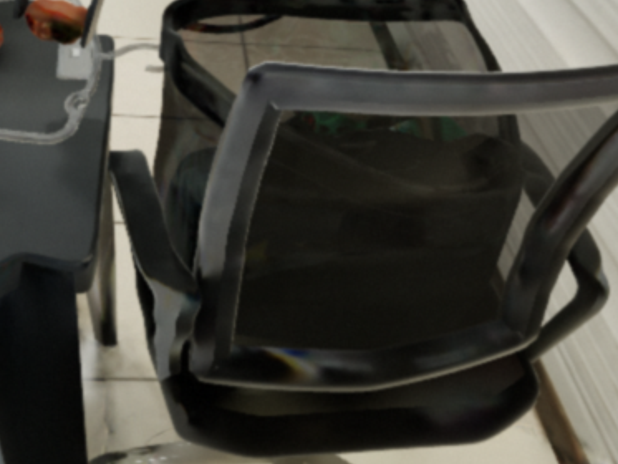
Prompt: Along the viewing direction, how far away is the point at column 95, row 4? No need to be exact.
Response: 94 centimeters

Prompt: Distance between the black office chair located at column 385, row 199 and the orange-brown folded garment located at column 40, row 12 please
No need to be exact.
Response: 44 centimeters

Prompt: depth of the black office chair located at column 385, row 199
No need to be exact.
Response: 86 centimeters

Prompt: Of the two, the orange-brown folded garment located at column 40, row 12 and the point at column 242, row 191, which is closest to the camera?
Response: the point at column 242, row 191

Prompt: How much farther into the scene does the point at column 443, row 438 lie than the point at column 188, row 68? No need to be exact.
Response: 15 centimeters

